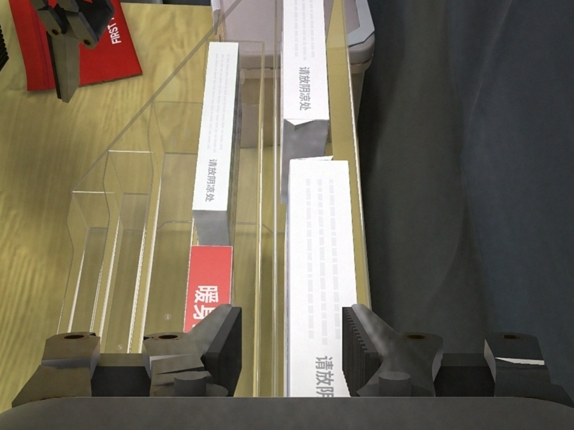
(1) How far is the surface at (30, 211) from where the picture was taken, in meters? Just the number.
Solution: 0.651
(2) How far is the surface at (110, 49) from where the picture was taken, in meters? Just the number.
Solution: 0.769
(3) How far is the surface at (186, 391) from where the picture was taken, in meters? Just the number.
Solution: 0.084
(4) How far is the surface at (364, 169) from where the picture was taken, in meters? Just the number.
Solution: 0.856
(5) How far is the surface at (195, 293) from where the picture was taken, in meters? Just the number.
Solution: 0.321
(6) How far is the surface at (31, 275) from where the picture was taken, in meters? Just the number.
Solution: 0.612
